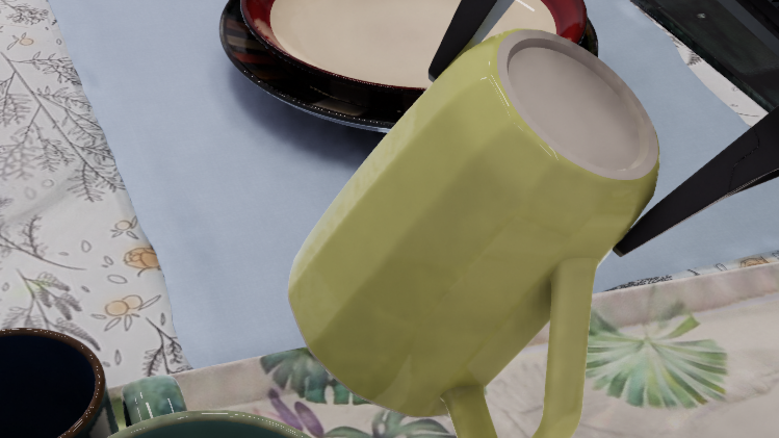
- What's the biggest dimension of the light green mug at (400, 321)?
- 12.9 centimetres
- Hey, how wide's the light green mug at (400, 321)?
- 8.4 centimetres
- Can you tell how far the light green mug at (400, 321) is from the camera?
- 35.5 centimetres
